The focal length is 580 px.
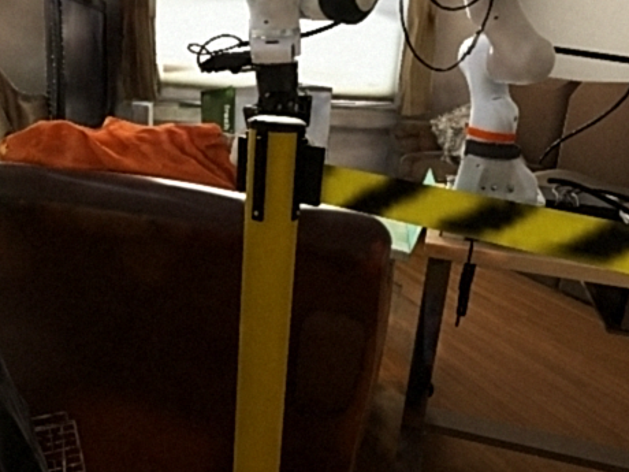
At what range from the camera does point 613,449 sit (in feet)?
5.375

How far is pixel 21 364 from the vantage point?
4.149ft

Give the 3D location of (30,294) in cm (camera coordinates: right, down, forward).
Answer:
(-57.7, 11.8, 115.7)

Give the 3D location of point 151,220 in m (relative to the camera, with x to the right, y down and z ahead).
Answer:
(-0.291, -0.027, 1.013)

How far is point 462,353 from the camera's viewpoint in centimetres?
232.0

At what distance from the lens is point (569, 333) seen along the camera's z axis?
2577 millimetres

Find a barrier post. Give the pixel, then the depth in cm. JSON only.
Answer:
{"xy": [276, 177], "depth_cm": 63.9}

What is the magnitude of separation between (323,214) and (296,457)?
518 mm

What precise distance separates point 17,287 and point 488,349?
1.815 m

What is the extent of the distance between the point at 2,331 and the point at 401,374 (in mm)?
1370

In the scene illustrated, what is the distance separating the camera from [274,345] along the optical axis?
27.91 inches

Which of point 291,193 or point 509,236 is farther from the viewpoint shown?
point 291,193

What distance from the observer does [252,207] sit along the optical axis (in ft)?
2.146

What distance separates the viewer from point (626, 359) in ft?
7.859

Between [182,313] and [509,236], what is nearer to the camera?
[509,236]

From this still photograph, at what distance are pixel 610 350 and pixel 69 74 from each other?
2.463 metres

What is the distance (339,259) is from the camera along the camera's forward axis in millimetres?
966
